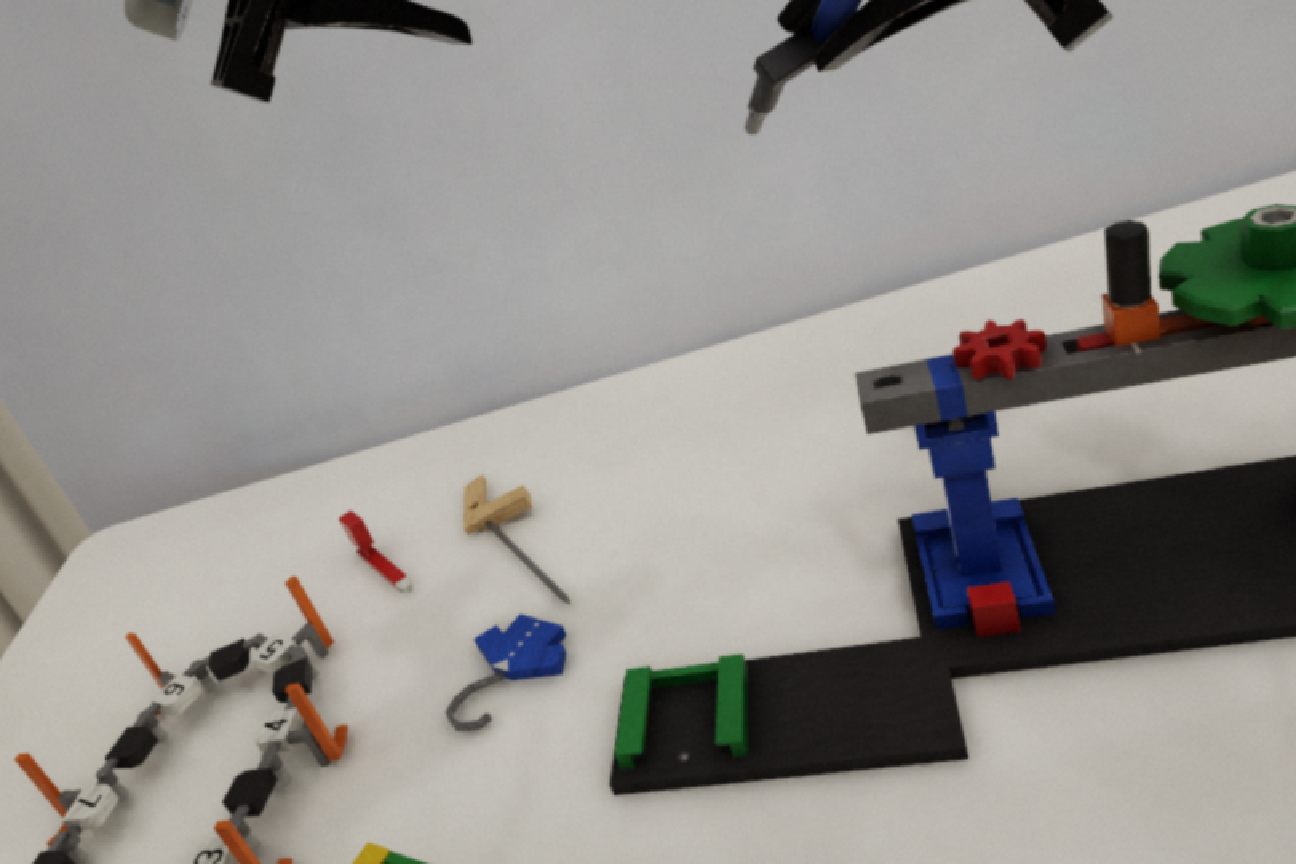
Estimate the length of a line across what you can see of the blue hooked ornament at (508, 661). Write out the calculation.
Actual span ≈ 7.4 cm
Edge pixels: (450, 702), (561, 626)
Apparent span = √((561 - 450)² + (702 - 626)²) = 135 px
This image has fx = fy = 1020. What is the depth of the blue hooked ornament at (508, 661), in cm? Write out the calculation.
Distance = focal length × actual span / apparent span = 1020 × 7.4 / 135 = 55.9 cm
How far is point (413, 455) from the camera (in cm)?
84.1
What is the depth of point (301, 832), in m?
0.53
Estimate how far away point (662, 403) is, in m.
0.79
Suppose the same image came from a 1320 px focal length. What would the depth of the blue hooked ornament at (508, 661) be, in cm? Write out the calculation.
Distance = focal length × actual span / apparent span = 1320 × 7.4 / 135 = 72.4 cm
